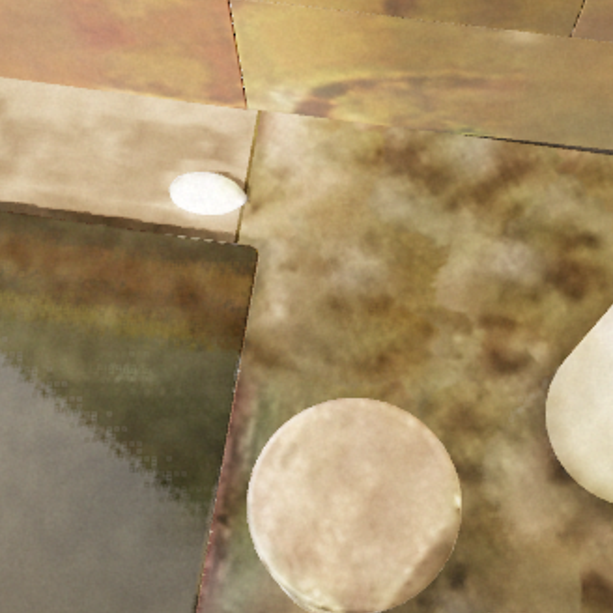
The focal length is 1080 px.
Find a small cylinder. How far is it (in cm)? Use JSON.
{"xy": [346, 537], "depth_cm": 14.7}
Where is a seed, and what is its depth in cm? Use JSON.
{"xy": [212, 195], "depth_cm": 24.3}
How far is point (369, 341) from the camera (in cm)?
23.7
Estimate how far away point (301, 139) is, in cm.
25.0
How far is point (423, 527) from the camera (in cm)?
14.7
